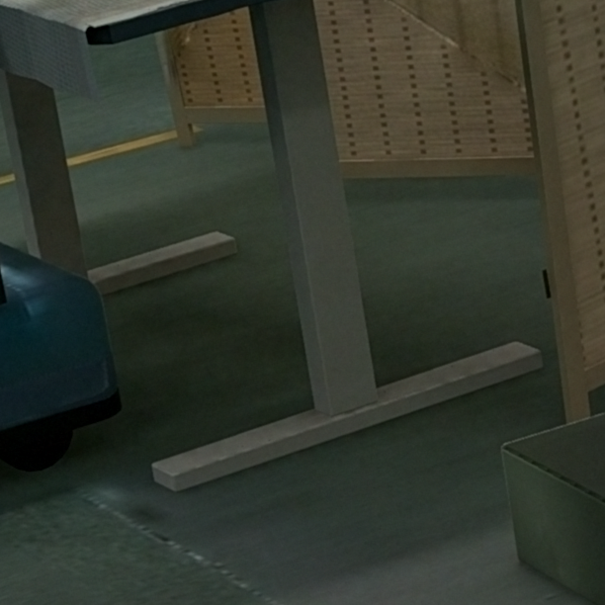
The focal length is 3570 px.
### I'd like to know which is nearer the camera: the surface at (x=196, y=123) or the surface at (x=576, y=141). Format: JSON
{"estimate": "surface at (x=576, y=141)"}

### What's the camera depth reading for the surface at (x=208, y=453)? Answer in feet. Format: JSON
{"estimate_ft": 16.7}

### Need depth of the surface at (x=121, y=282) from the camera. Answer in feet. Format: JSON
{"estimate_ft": 19.8}

